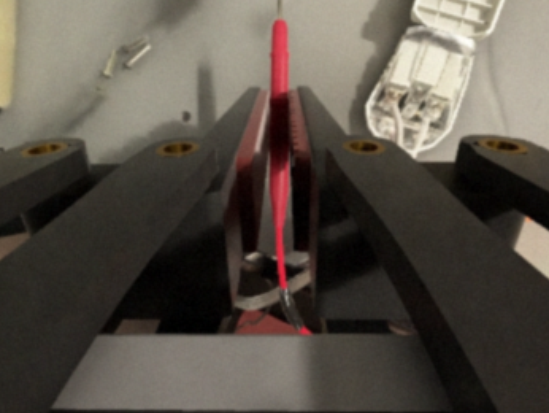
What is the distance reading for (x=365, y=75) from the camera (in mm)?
168

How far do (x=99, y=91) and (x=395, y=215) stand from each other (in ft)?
0.631

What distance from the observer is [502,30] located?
0.535 ft

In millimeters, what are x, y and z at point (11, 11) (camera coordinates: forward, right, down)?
(167, -145, -110)

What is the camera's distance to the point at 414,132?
0.538ft

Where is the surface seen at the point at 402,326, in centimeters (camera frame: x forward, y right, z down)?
(20.6, 8.0, 7.1)

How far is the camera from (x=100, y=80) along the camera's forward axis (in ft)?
0.565

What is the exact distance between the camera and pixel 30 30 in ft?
0.560

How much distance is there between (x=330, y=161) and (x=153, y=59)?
167 mm

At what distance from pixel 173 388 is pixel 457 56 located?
17.6 cm

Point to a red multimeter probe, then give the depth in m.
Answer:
[283, 72], 0.118 m

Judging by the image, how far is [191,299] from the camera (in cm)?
5.3

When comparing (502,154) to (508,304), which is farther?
(502,154)

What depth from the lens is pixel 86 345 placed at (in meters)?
0.023

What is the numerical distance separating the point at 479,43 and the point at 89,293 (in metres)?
0.214

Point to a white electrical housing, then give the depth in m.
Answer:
(413, 70), 0.147 m

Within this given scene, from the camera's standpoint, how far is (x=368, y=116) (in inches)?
6.26
